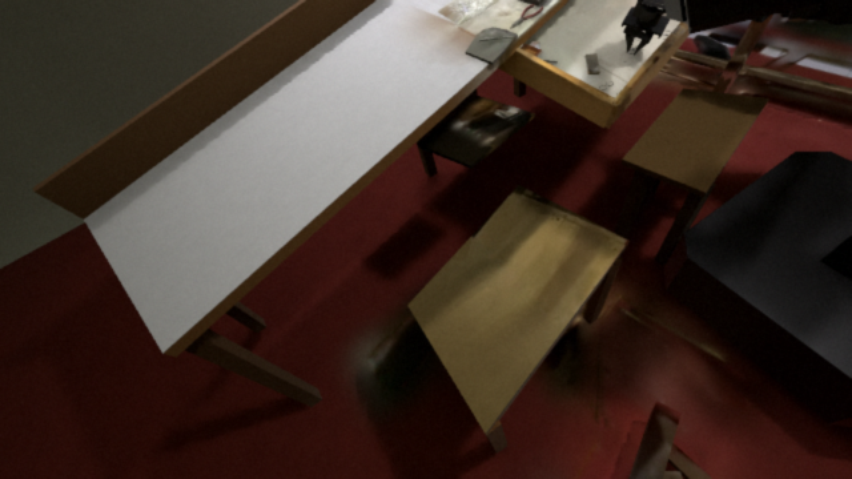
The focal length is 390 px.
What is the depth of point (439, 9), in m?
1.139
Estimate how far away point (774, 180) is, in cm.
118.3
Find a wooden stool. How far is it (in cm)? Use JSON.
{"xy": [477, 301], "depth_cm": 97.9}
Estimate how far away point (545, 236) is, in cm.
104.0
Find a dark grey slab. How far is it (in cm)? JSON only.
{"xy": [487, 48], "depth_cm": 101.3}
